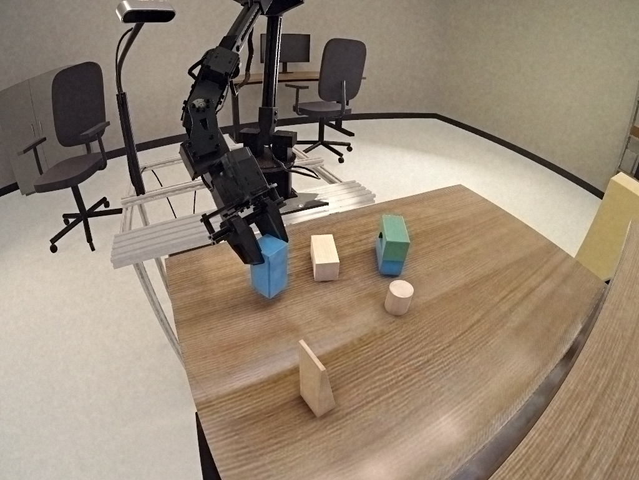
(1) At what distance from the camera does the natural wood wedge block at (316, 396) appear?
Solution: 209 mm.
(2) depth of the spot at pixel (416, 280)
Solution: 384 mm.
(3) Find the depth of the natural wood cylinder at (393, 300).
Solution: 324 mm.
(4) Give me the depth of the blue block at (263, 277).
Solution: 312 mm.
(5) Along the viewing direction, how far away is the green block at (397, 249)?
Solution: 357 mm.
